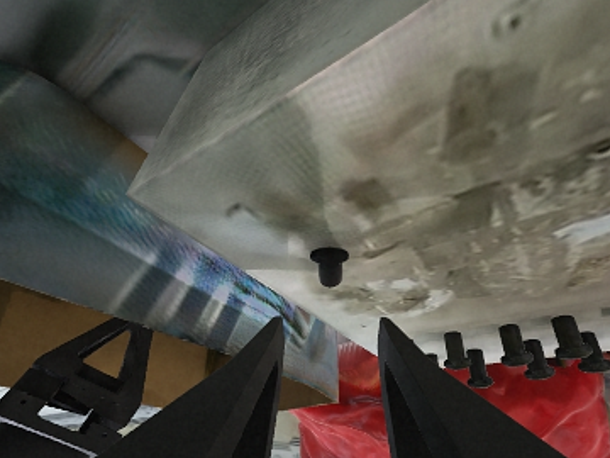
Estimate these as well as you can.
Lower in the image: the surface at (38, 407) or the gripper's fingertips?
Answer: the surface at (38, 407)
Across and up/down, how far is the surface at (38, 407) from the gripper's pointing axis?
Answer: left: 15.8 cm, then down: 7.9 cm
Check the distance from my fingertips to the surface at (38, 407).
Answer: about 17.8 cm
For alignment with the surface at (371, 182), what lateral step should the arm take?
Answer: right: 1.2 cm
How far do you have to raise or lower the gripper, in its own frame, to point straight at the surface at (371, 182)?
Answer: up: 5.2 cm
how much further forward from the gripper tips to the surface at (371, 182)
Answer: about 0.8 cm
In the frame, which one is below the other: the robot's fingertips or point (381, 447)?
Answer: point (381, 447)
